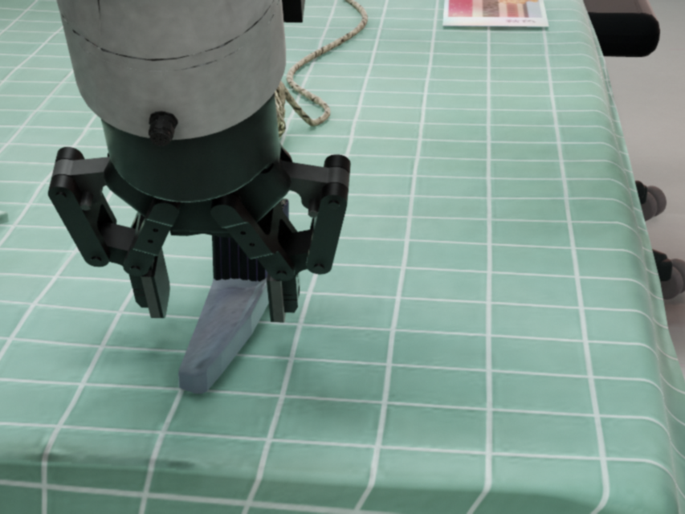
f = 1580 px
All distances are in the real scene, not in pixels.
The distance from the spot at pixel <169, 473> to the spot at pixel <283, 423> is 0.061 meters.
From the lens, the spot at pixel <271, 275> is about 0.750 meters away.
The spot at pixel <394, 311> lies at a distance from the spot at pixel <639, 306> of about 0.130 meters.
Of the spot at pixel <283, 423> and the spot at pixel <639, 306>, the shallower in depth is the spot at pixel <283, 423>.
